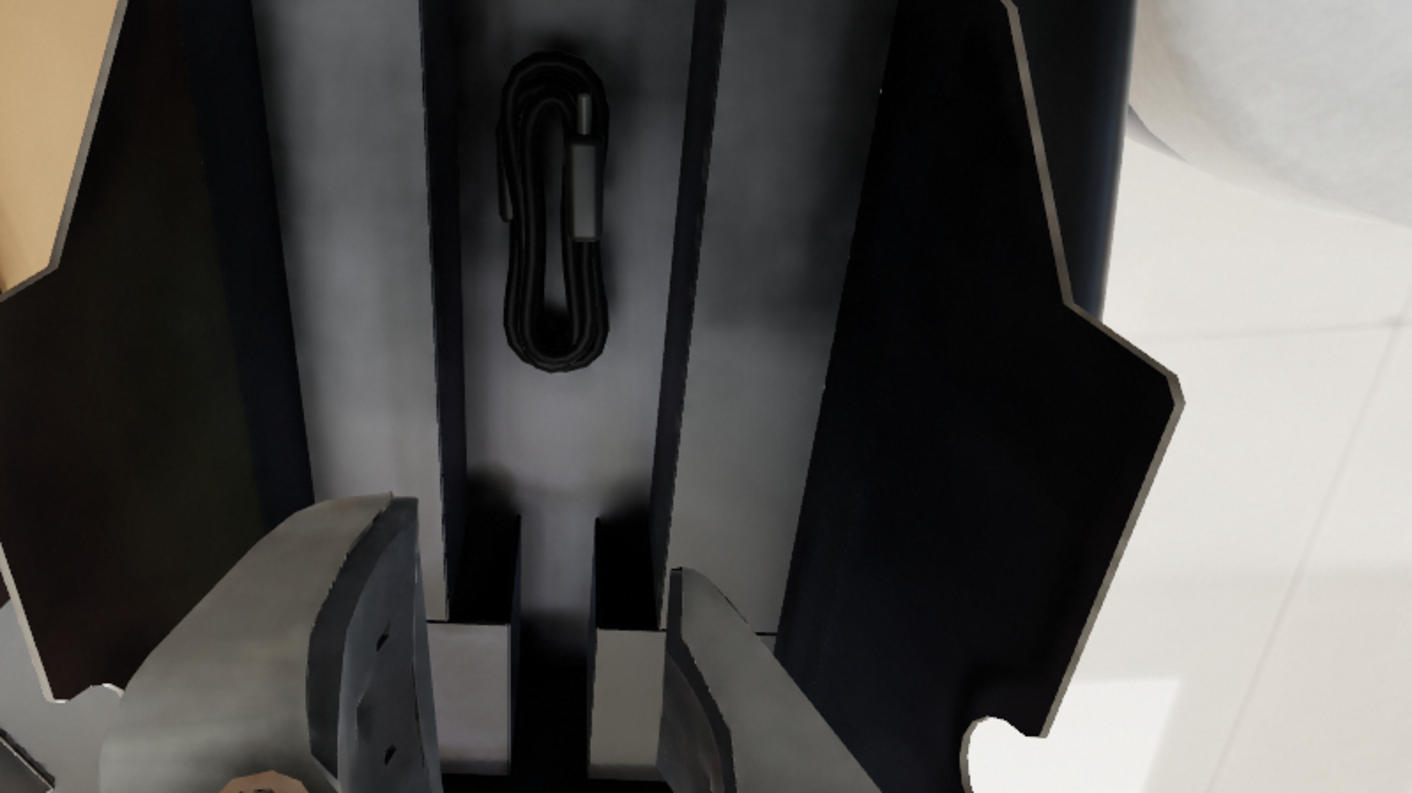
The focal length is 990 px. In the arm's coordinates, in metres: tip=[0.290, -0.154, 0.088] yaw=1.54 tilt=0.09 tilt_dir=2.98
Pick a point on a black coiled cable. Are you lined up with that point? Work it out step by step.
Black coiled cable: pixel (515, 158)
Going straight down, the gripper lands at: (563, 296)
Gap right in the picture ~ -0.009 m
Gap up in the picture ~ 0.033 m
Picture right, in the arm's axes = (cos(yaw), sin(yaw)) = (cos(1.54), sin(1.54)) = (0.031, 1.000)
Picture up, in the arm's axes = (-sin(yaw), cos(yaw)) = (-1.000, 0.031)
Move = gap right * picture right + gap up * picture up = -0.009 * (0.031, 1.000) + 0.033 * (-1.000, 0.031) = (-0.033, -0.008) m
New position = tip + move = (0.290, -0.154) + (-0.033, -0.008) = (0.257, -0.162) m
Length of the move = sqrt((-0.033)**2 + (-0.008)**2) = 0.034 m
Lined up (within 0.02 m)? 0.034 >= 0.02, so no
